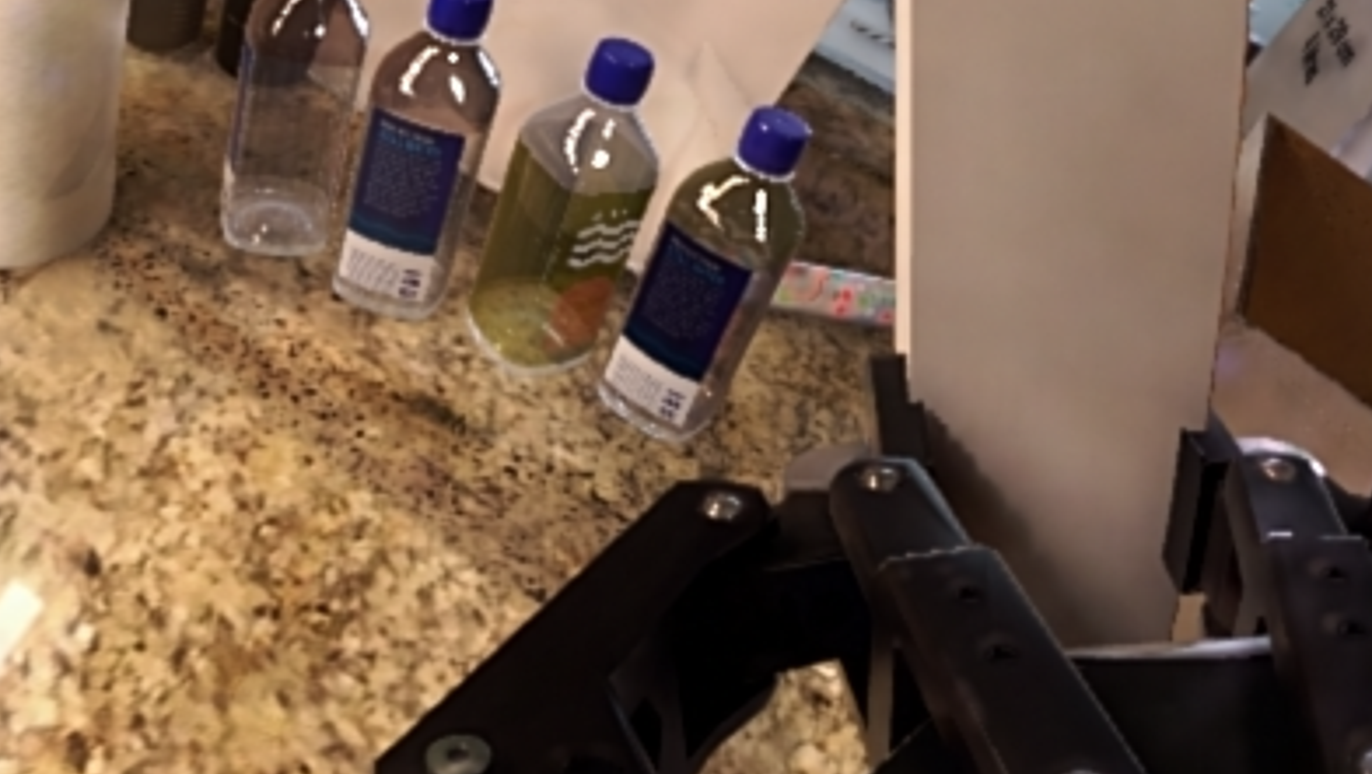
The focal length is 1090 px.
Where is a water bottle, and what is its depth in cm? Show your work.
Location: (750, 225)
Endpoints: (644, 264), (758, 321)
Size in pixels = √((758 − 644)² + (321 − 264)²) = 127 px
Real size ≈ 6.1 cm
Distance = focal length × real size ÷ size in pixels = 1090 × 6.1 ÷ 127 = 52.4 cm
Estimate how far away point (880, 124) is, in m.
0.71
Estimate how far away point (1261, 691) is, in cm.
9.1
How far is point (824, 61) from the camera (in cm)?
75.9
